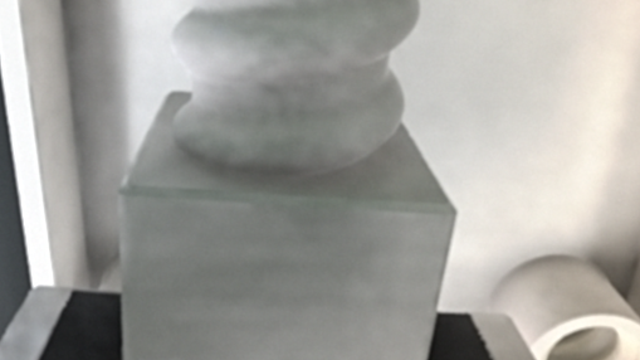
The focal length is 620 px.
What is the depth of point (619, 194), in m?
0.16
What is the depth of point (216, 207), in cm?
5.4
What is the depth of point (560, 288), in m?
0.15
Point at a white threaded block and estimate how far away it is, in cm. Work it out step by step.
Location: (336, 233)
Endpoints: (128, 171), (432, 171)
Size in pixels = 432 − 128 = 304 px
Actual size ≈ 2.9 cm
Distance from the camera = focal length × actual size / size in pixels = 620 × 2.9 / 304 = 5.9 cm
